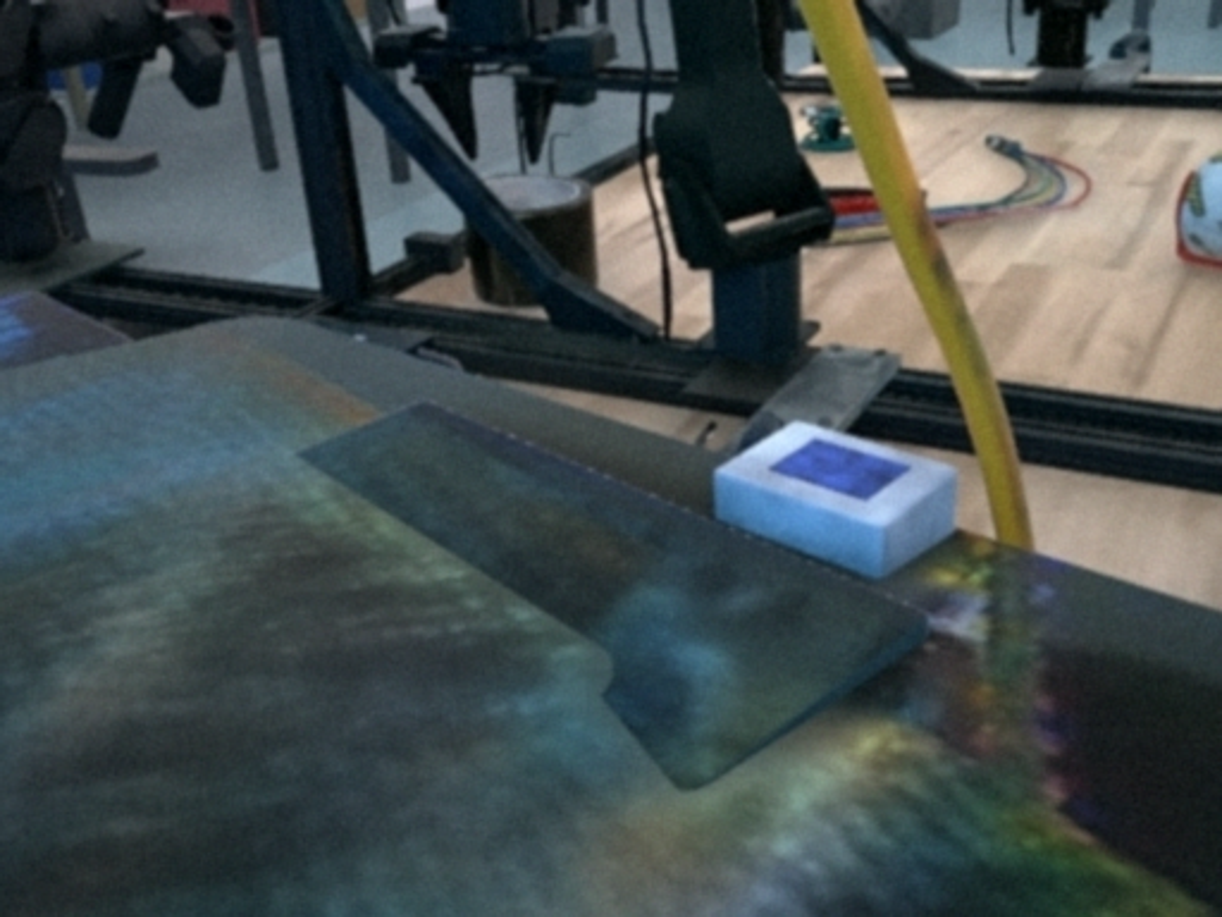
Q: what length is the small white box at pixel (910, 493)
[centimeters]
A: 6.0 cm
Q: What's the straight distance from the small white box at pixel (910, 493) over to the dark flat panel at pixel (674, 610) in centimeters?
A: 6.9 cm
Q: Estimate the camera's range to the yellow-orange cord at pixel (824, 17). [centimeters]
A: 26.9 cm
